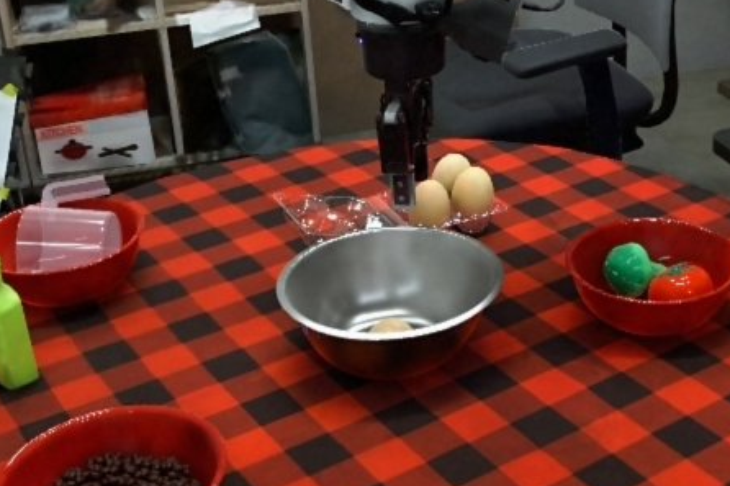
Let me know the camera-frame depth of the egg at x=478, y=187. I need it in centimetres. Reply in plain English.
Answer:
From where the picture was taken, the egg at x=478, y=187 is about 130.1 centimetres away.
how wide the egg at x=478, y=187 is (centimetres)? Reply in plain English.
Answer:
The physical width of the egg at x=478, y=187 comes out to 4.4 centimetres.
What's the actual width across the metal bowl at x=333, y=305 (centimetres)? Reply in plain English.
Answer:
The metal bowl at x=333, y=305 is roughly 17.8 centimetres across.
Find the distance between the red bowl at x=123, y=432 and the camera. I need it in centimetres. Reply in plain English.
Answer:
The red bowl at x=123, y=432 sits 96.1 centimetres from the camera.
